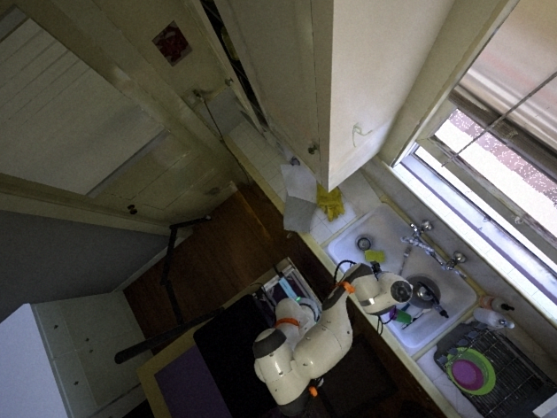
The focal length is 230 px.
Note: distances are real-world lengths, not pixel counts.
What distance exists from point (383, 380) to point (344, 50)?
8.080 ft

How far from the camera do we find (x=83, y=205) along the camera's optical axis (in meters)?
1.453

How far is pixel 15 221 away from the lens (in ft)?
4.110

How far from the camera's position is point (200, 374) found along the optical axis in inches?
54.40

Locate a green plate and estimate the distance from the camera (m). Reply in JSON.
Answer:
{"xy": [483, 363], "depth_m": 1.082}

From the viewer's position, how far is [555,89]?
442 mm

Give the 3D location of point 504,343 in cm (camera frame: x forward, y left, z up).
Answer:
(114.7, -111.8, -66.4)

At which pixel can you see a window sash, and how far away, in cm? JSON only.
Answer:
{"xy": [545, 244], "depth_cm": 77.2}

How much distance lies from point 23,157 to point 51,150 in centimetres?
10.4

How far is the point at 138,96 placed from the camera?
3.901 feet

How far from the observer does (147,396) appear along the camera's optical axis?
55.58 inches

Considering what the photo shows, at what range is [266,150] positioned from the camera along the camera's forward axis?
1641 millimetres

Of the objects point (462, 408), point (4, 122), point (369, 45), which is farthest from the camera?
point (462, 408)

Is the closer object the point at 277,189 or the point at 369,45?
the point at 369,45

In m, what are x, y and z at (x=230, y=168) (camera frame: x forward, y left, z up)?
(2.099, 0.428, 0.362)

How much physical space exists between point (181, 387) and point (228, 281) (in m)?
1.092

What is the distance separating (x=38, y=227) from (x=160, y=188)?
721 millimetres

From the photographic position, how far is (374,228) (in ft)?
5.105

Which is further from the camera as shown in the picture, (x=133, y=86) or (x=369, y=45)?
(x=133, y=86)
